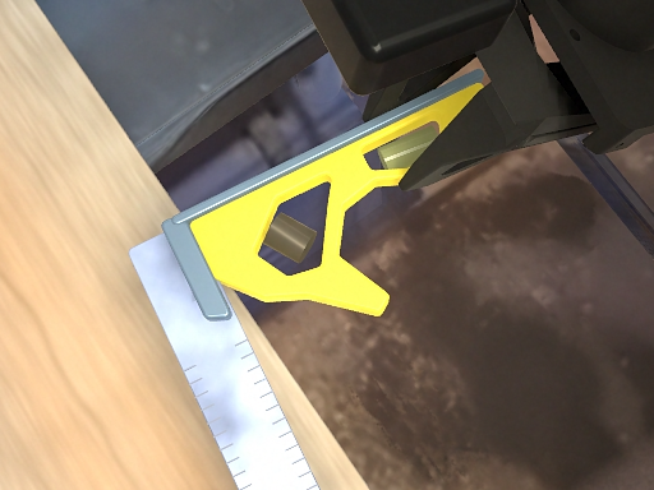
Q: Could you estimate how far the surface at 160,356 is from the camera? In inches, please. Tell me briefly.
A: About 19.1 inches from the camera.
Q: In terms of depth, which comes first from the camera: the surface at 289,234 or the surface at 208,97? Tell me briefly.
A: The surface at 289,234 is nearer.
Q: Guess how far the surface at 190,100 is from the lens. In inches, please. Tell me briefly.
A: Roughly 21.2 inches.
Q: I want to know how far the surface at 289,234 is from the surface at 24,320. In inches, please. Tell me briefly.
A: Estimated: 6.4 inches.
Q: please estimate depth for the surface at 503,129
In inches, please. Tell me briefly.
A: I'd say 12.7 inches.
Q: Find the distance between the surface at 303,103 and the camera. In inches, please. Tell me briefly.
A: It's about 44.5 inches away.
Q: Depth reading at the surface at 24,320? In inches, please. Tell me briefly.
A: About 19.4 inches.
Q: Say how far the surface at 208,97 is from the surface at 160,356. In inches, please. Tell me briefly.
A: Roughly 5.2 inches in a straight line.
